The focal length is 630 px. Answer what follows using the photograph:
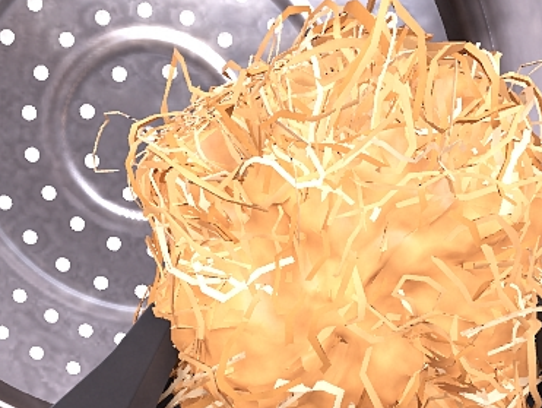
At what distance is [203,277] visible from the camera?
0.107 metres

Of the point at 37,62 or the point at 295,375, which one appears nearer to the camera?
the point at 295,375

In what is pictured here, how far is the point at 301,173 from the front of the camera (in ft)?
0.326

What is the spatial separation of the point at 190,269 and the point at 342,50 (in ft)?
0.145

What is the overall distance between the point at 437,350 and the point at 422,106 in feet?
0.137

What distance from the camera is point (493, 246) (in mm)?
100

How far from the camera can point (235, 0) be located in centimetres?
25.0

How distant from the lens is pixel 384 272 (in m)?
0.102

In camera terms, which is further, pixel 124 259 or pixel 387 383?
pixel 124 259

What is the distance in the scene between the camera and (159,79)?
258 millimetres

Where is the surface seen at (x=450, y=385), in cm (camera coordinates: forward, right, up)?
(11.0, 3.2, -3.2)

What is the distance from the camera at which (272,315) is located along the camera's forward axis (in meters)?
0.105

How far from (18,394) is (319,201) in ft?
0.779

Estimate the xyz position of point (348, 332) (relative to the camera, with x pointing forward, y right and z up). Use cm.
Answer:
(10.5, 1.3, -2.1)

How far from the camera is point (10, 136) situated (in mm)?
266

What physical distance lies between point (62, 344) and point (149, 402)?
0.196 meters
